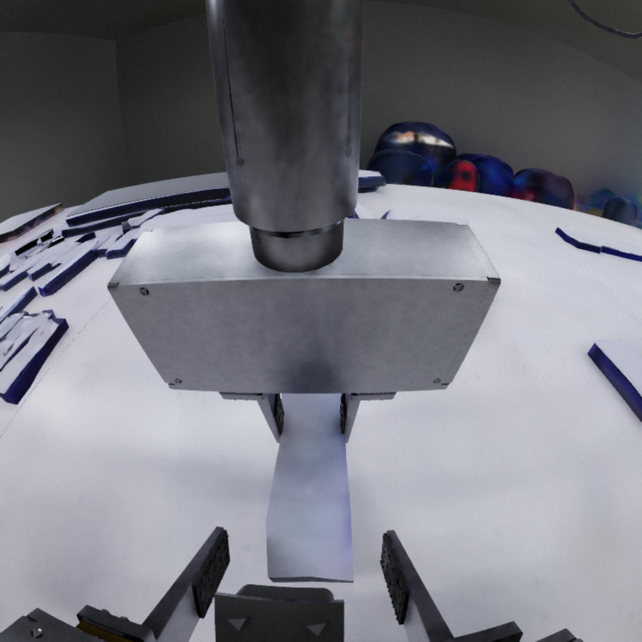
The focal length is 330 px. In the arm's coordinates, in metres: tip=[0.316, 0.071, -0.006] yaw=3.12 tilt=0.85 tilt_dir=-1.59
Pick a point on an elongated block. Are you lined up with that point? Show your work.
Elongated block: at (312, 514)
Where the gripper would land if it went straight down: (307, 563)
Gap right in the picture ≈ 0.003 m
Gap up in the picture ≈ 0.036 m
Picture right, in the arm's axes = (cos(yaw), sin(yaw)) = (cos(3.12), sin(3.12)) = (-1.000, 0.022)
Picture up, in the arm's axes = (-sin(yaw), cos(yaw)) = (-0.022, -1.000)
Move = gap right × picture right + gap up × picture up = 0.003 × (-1.000, 0.022) + 0.036 × (-0.022, -1.000) = (-0.004, -0.036) m
Goal = tip + move = (0.316, 0.071) + (-0.004, -0.036) = (0.312, 0.035) m
Distance to move = √((-0.004)² + (-0.036)²) = 0.036 m
Lined up (within 0.02 m)? 0.036 ≥ 0.02, so no
